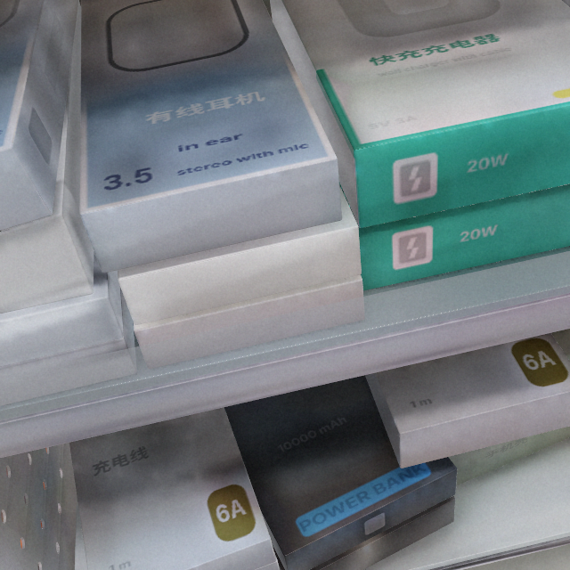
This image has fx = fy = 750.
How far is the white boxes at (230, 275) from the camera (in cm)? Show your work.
Real size ≈ 7.8 cm
Edge pixels: (130, 313), (357, 227)
Size in pixels = √((357 - 130)² + (313 - 227)²) = 243 px
Depth = focal length × real size / size in pixels = 750 × 7.8 / 243 = 24.1 cm
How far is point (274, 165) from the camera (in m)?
0.227
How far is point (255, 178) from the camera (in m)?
0.225
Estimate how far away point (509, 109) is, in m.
0.237
